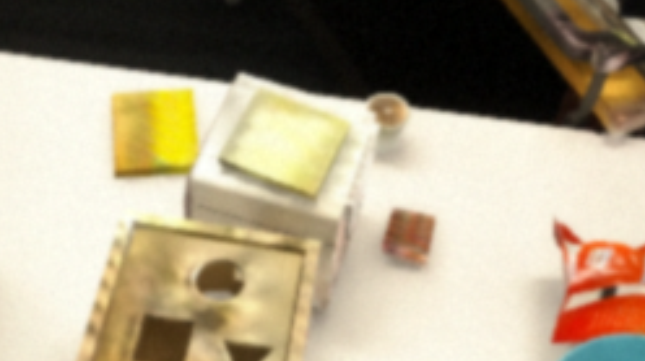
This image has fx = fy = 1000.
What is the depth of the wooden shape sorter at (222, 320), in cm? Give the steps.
Actual size ~ 11.8 cm
Endpoints: (114, 303), (288, 331)
Size in pixels = sqrt((288 - 114)**2 + (331 - 303)**2) = 176 px
Distance = focal length * actual size / size in pixels = 1000 * 11.8 / 176 = 67.0 cm
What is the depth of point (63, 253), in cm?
85.0
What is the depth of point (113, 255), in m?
0.69
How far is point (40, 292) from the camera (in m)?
0.83
